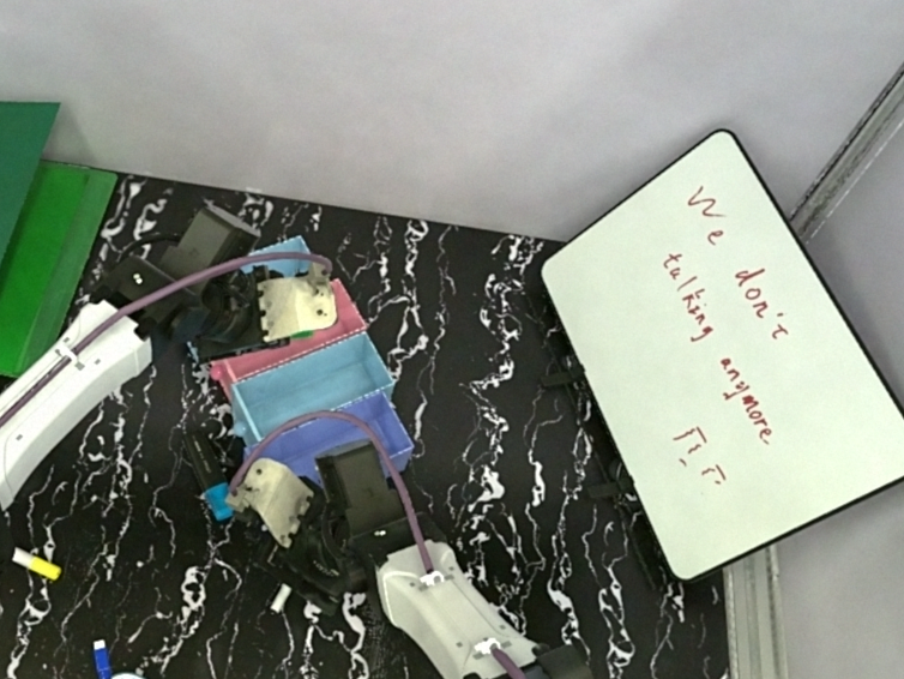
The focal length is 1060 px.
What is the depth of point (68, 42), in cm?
124.1
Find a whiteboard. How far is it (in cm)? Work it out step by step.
Position in the image: (655, 340)
Edges: (601, 216), (796, 533)
Apparent size = √((796 − 601)² + (533 − 216)²) = 372 px
Actual size ≈ 41.6 cm
Depth = focal length × actual size / apparent size = 1060 × 41.6 / 372 = 118.5 cm
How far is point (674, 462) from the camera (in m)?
1.16
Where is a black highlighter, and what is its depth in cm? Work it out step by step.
Position in the image: (194, 439)
Edges: (190, 431), (215, 487)
Apparent size = √((215 − 190)² + (487 − 431)²) = 61 px
Actual size ≈ 7.2 cm
Depth = focal length × actual size / apparent size = 1060 × 7.2 / 61 = 125.1 cm
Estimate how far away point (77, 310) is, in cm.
129.9
